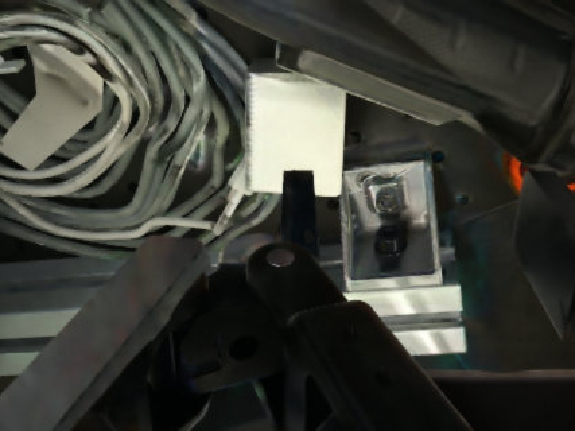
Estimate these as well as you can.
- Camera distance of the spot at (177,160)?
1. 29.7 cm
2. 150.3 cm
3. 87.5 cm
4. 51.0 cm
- 1
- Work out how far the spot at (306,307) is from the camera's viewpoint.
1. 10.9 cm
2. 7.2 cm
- 1
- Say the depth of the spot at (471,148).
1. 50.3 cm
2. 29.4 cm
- 2
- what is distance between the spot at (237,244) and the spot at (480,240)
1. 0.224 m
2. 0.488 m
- 1
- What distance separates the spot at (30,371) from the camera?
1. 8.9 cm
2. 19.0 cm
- 1
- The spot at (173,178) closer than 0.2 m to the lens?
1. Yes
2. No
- 2
